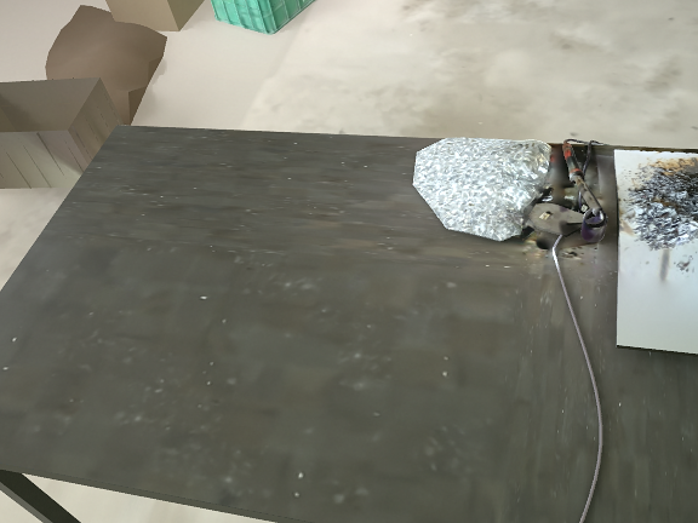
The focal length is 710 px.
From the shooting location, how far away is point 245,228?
1.549 metres

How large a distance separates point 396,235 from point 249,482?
57.7cm

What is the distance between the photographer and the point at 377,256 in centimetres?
143.3

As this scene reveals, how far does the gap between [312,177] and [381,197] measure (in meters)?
0.183

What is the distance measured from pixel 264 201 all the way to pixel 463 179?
0.445 metres

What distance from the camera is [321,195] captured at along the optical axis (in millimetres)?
1577

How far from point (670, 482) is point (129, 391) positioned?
93.2 cm

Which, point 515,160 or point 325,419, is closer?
point 325,419

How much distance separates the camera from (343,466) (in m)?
1.149

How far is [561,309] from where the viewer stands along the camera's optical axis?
4.187ft

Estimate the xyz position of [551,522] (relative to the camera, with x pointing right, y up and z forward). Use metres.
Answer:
(0.300, -0.386, 1.036)

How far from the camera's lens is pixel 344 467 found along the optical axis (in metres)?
1.147

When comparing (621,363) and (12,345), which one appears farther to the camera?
(12,345)

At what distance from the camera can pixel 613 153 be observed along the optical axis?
1.477 m

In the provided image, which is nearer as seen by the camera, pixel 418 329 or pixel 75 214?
pixel 418 329

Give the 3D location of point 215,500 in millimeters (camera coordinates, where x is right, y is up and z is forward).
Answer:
(-216, -386, 1148)

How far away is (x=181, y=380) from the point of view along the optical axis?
4.307 feet
